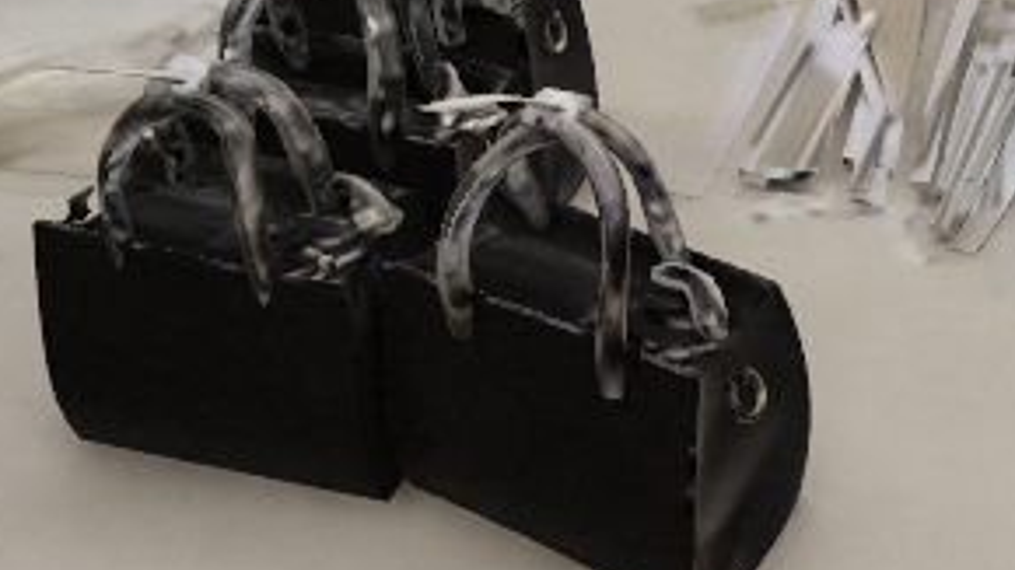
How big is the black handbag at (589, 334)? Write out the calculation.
Physical size ≈ 21.4 cm
Edge pixels: (423, 253), (808, 442)
Size in the image = √((808 - 423)² + (442 - 253)²) = 429 px
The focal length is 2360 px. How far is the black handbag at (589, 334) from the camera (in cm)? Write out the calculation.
Depth = focal length × physical size / size in the image = 2360 × 21.4 / 429 = 117.7 cm
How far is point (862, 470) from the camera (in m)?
1.216
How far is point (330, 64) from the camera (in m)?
1.331
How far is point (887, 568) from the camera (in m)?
1.158
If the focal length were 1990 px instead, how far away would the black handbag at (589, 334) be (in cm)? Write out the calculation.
Depth = focal length × physical size / size in the image = 1990 × 21.4 / 429 = 99.3 cm
